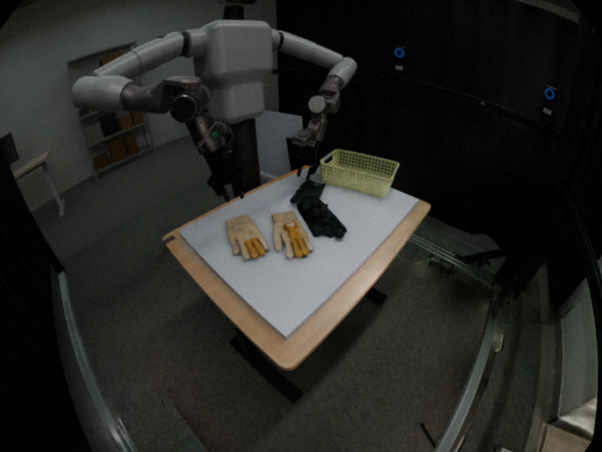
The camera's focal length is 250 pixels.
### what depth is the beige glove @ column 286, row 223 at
72.3 centimetres.

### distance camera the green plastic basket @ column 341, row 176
90.0 centimetres.

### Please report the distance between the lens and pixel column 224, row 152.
53.0 centimetres.

